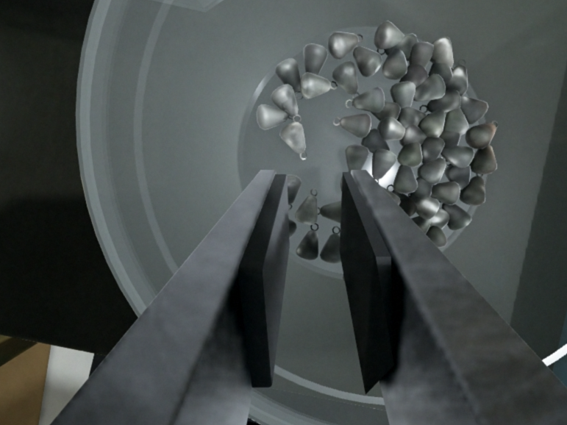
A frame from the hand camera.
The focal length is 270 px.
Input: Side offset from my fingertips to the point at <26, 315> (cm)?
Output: left 11.9 centimetres
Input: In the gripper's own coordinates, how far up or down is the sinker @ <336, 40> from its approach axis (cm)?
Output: up 4.8 centimetres
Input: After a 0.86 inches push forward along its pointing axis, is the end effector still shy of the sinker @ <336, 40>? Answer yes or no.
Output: yes
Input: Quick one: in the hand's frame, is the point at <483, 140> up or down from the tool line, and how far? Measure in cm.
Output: up 1.5 centimetres
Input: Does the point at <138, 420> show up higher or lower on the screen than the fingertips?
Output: lower
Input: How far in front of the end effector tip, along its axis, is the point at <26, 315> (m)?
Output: 0.020 metres
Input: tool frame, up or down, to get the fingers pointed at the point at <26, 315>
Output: down
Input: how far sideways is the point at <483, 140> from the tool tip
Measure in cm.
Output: right 6.2 centimetres
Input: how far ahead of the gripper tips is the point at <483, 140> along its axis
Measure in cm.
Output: 2.8 centimetres
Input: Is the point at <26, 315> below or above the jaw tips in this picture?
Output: below
